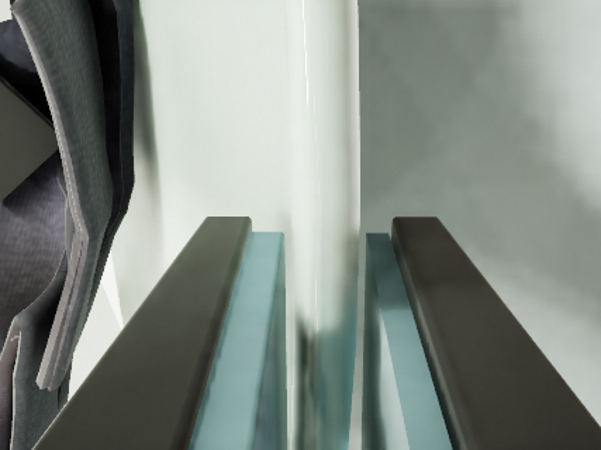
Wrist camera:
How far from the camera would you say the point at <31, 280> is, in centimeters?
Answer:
approx. 18.2 centimeters
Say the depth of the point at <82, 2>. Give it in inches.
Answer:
approx. 5.8 inches
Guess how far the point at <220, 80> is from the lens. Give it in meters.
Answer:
approx. 0.089 meters
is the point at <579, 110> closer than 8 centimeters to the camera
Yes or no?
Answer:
no
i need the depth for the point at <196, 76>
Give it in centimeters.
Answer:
approx. 10.3 centimeters
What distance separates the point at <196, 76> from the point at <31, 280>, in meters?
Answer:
approx. 0.101 meters
